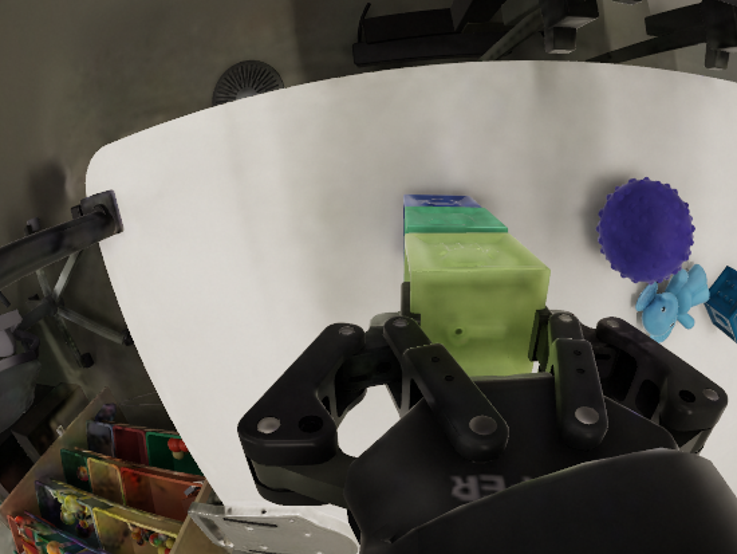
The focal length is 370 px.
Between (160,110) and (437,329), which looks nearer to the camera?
(437,329)

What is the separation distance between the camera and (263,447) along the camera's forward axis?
0.244 feet

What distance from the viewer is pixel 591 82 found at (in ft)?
0.771

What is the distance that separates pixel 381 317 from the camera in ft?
0.457

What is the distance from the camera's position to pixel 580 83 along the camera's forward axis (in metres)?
0.237

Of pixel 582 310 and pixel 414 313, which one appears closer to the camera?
pixel 414 313

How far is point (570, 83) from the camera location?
0.238 metres

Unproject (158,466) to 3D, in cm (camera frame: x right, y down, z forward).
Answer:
(-85.2, 77.6, 119.8)

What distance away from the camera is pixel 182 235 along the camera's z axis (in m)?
0.314

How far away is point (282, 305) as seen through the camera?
332 millimetres

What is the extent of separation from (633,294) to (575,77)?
0.703 ft

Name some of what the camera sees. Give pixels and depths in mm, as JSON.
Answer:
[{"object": "purple ball", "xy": [655, 251], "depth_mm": 204}, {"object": "dark blue block", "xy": [726, 313], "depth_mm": 252}, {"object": "grey metal plate", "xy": [245, 525], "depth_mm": 466}, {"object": "blue toy", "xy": [651, 303], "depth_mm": 286}]

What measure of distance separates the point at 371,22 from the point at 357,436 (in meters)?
0.875

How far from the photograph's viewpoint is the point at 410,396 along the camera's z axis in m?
0.102

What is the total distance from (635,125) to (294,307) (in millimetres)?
352

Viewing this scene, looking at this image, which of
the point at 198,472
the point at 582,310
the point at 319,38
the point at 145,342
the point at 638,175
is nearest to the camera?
the point at 638,175

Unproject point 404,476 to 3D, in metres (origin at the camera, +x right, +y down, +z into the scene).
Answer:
(0.007, 0.041, 0.067)

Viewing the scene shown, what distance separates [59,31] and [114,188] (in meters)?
1.384
